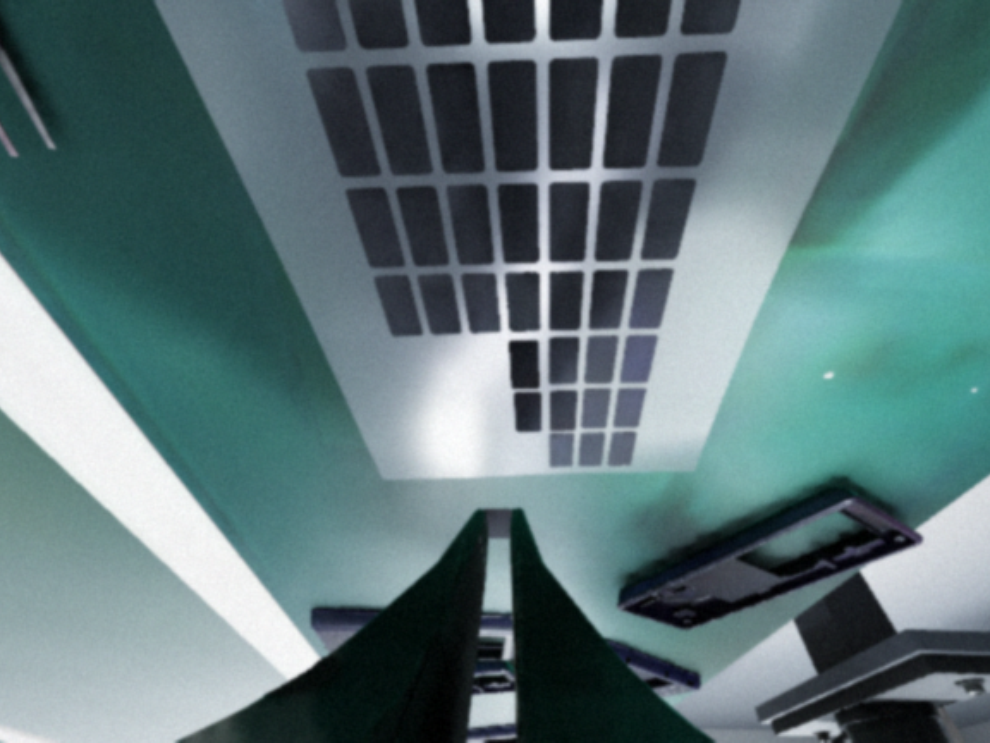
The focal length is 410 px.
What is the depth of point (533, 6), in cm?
6.4
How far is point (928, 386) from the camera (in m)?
0.126
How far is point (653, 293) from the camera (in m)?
0.101
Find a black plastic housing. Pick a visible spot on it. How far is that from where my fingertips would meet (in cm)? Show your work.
Where the fingertips would meet: at (497, 507), depth ~ 12.2 cm
Black plastic housing: at (693, 604), depth ~ 23.0 cm
Forward = object depth - fingertip depth = 23.0 - 12.2 = 10.8 cm
Right of the fingertips ~ 10.3 cm
Down from the fingertips ~ 9.2 cm
Total distance = sqrt(forward**2 + right**2 + down**2) = sqrt(10.8**2 + 10.3**2 + 9.2**2) = 17.5 cm
